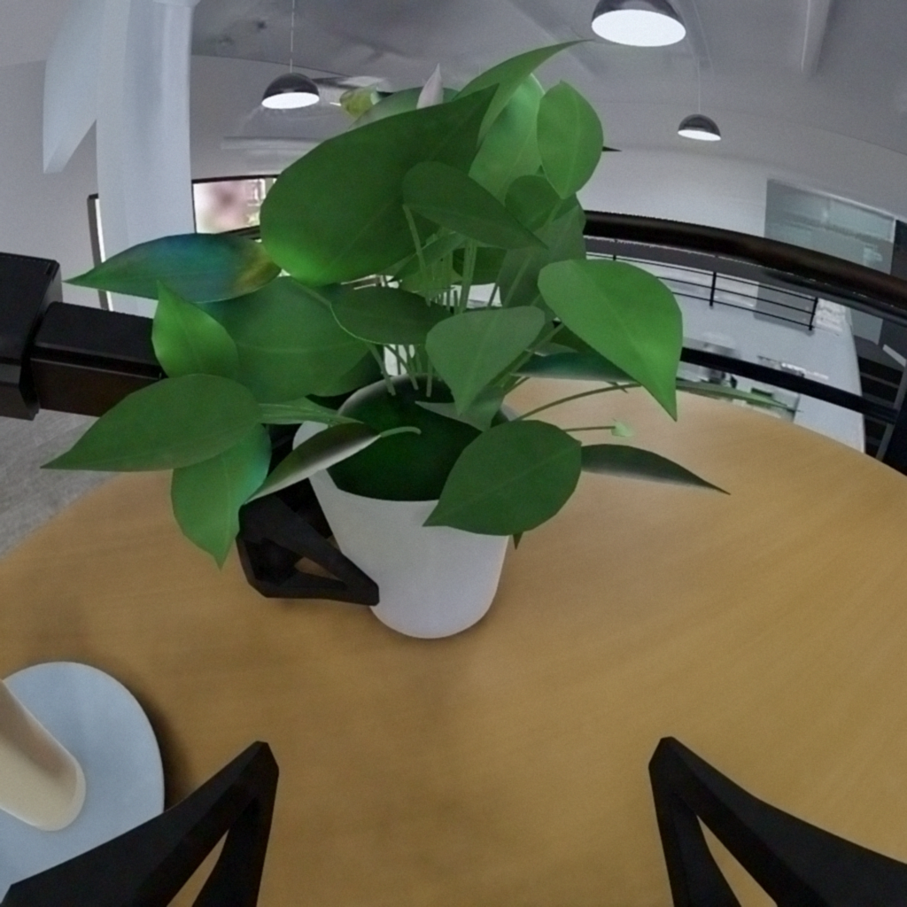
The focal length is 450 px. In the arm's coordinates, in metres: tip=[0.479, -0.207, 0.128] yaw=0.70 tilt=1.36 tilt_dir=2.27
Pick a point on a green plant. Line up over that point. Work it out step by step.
Green plant: pixel (473, 216)
Where the gripper would land: (461, 838)
Error right in the picture ≈ 0.002 m
Error up in the picture ≈ 0.080 m
Picture right, in the arm's axes = (cos(yaw), sin(yaw)) = (cos(0.70), sin(0.70)) = (0.765, 0.644)
Picture up, in the arm's axes = (-sin(yaw), cos(yaw)) = (-0.644, 0.765)
Move = error right * picture right + error up * picture up = 0.002 * (0.765, 0.644) + 0.080 * (-0.644, 0.765) = (-0.050, 0.062) m
New position = tip + move = (0.479, -0.207) + (-0.050, 0.062) = (0.429, -0.145) m
Distance to move = sqrt((-0.050)^2 + 0.062^2) = 0.080 m
Lined up before the move (within 0.02 m)? 0.080 >= 0.02, so no
